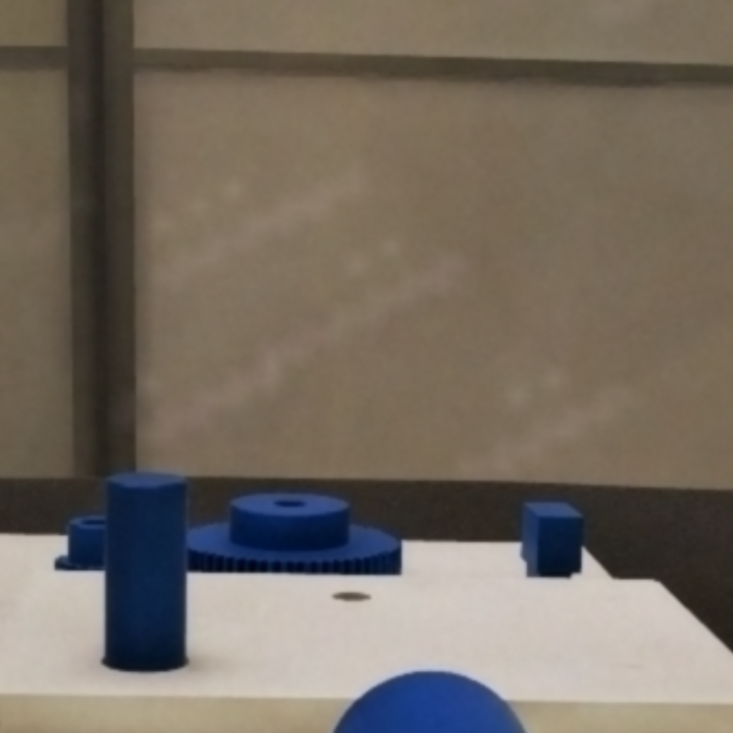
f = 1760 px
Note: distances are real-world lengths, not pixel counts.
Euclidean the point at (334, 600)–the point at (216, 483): 28.2 cm
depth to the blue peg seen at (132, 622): 33.2 cm
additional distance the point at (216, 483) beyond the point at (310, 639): 31.4 cm
